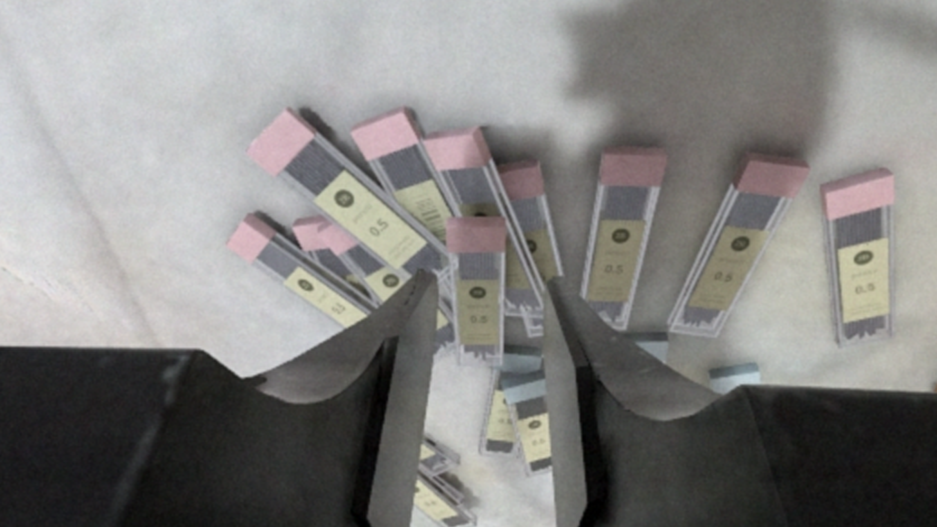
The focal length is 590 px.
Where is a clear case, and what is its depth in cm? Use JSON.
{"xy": [623, 199], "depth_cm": 18.0}
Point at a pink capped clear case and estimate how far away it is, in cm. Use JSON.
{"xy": [403, 147], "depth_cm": 17.5}
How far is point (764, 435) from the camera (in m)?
0.035
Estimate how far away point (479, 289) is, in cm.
19.4
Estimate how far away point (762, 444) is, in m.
0.035
